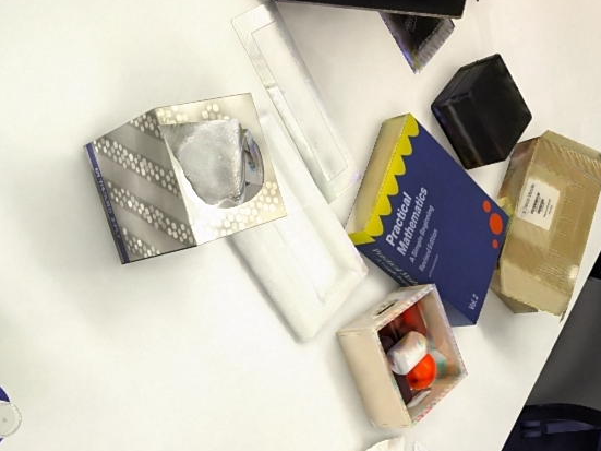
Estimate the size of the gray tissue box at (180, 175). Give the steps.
True size: about 16.4 cm
Edge pixels: (101, 201), (267, 147)
Size in the image = sqrt((267 - 101)^2 + (201 - 147)^2) = 175 px
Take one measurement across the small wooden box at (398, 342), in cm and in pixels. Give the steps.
True size: about 14.9 cm
Edge pixels: (381, 300), (427, 413)
Size in the image = sqrt((427 - 381)^2 + (413 - 300)^2) = 122 px
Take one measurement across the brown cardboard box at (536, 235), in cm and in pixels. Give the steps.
True size: about 29.3 cm
Edge pixels: (516, 313), (564, 136)
Size in the image = sqrt((564 - 516)^2 + (313 - 136)^2) = 183 px
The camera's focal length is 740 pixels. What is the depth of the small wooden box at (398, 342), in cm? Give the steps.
Depth = focal length * true size / size in the image = 740 * 14.9 / 122 = 90.4 cm
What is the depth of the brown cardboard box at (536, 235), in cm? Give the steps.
Depth = focal length * true size / size in the image = 740 * 29.3 / 183 = 118.5 cm
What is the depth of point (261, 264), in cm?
79.7
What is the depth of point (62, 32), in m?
0.689
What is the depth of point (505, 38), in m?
1.212
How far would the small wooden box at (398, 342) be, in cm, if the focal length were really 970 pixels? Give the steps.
Depth = focal length * true size / size in the image = 970 * 14.9 / 122 = 118.5 cm
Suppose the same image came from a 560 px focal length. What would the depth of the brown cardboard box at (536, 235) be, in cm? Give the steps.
Depth = focal length * true size / size in the image = 560 * 29.3 / 183 = 89.7 cm
